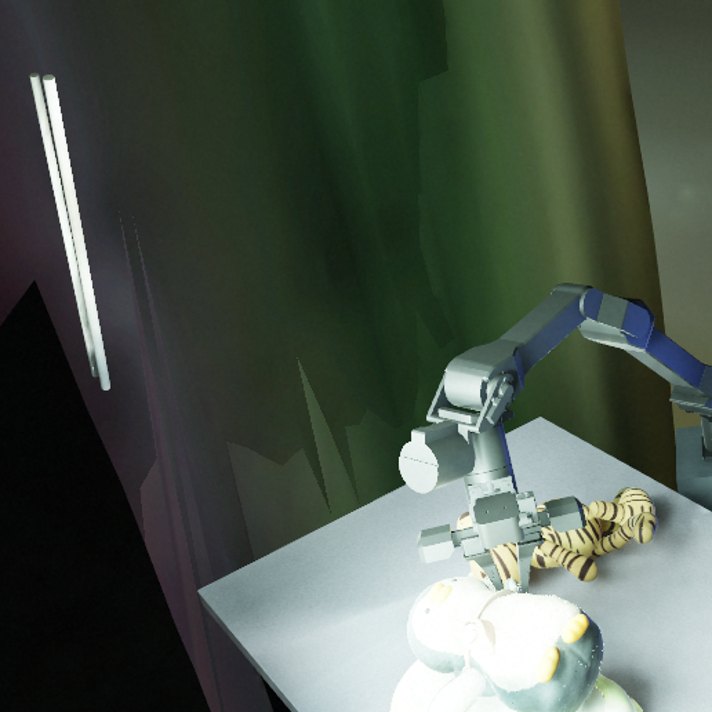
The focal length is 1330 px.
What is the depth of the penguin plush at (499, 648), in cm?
145.0
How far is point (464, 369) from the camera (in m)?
1.436
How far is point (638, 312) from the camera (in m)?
1.582
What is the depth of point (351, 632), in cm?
168.8
